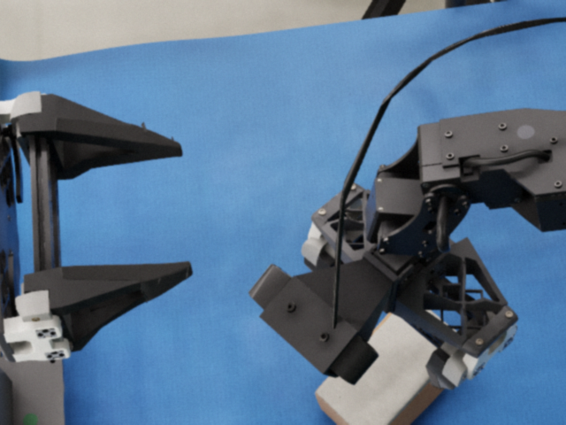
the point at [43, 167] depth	0.90 m
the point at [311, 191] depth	1.27 m
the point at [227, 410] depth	1.20 m
